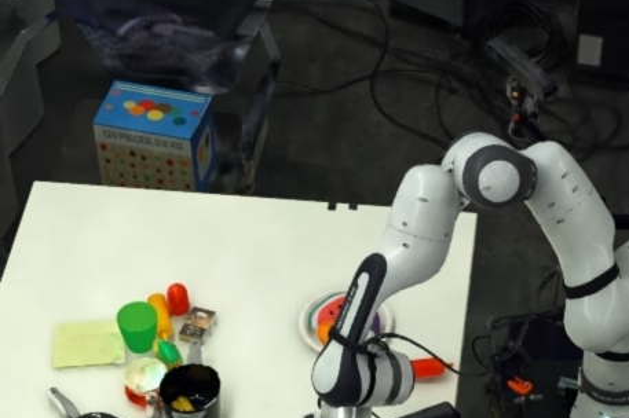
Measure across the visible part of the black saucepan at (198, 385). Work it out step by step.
Actual size ≈ 11.1 cm
Opposite edges: (159, 393), (220, 382)
Size in the image = sqrt((220 - 159)^2 + (393 - 382)^2) = 62 px
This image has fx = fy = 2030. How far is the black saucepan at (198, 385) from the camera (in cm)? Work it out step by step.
Depth = focal length * actual size / size in the image = 2030 * 11.1 / 62 = 363.4 cm
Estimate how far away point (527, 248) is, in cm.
512.2
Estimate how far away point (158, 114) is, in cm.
457.0
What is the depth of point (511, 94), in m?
3.734
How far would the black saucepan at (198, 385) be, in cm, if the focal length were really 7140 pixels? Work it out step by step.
Depth = focal length * actual size / size in the image = 7140 * 11.1 / 62 = 1278.3 cm
